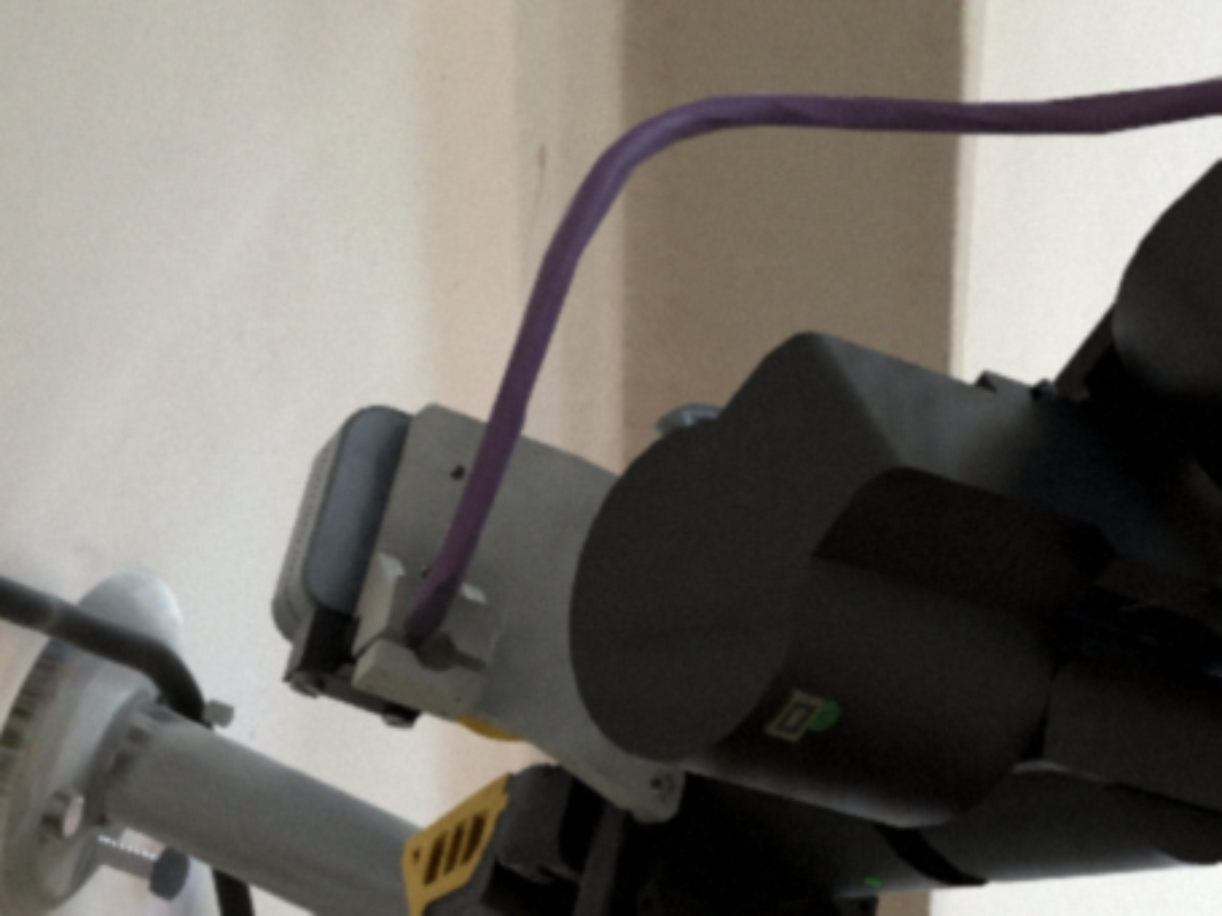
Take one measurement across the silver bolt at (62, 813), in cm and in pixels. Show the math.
True size ≈ 1.2 cm
Opposite edges: (53, 841), (71, 787)
Apparent size = sqrt((71 - 53)^2 + (841 - 787)^2) = 57 px
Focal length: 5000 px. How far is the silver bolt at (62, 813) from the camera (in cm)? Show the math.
Distance = focal length * true size / apparent size = 5000 * 1.2 / 57 = 105.3 cm
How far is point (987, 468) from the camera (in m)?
0.80
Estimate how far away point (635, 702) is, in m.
0.81
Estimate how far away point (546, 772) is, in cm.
92.2
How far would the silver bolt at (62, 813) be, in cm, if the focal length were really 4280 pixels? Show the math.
Distance = focal length * true size / apparent size = 4280 * 1.2 / 57 = 90.1 cm
